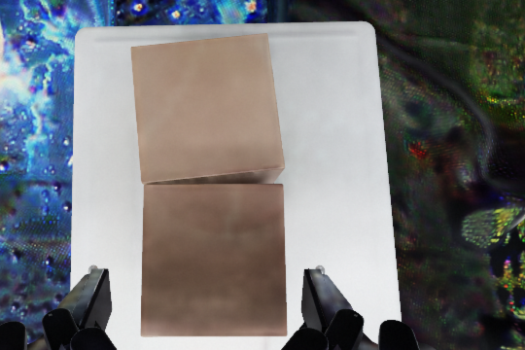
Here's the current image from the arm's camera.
For the light brown block at [229, 253], the width is 2.2 inches.
